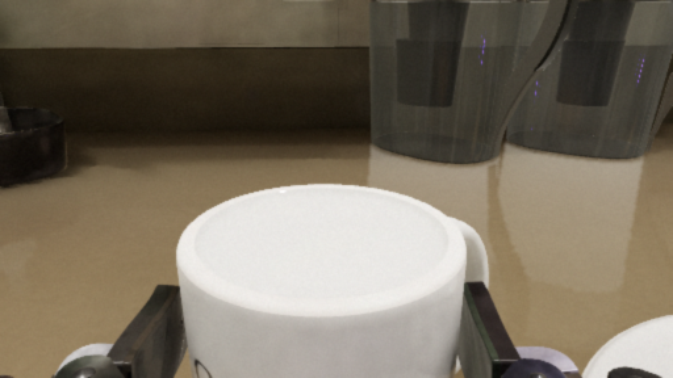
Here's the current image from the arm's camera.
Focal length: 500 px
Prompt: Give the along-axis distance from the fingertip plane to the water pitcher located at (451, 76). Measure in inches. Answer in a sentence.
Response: In the gripper's forward direction, the gap from the tips to the water pitcher located at (451, 76) measures 14.0 inches.

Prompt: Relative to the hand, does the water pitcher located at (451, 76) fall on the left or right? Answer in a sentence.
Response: With the gripper as reference, the water pitcher located at (451, 76) sits to the right.

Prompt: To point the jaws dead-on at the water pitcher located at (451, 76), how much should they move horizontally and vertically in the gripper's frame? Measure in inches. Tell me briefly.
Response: Go 4.6 inches to the right and 1.1 inches up.

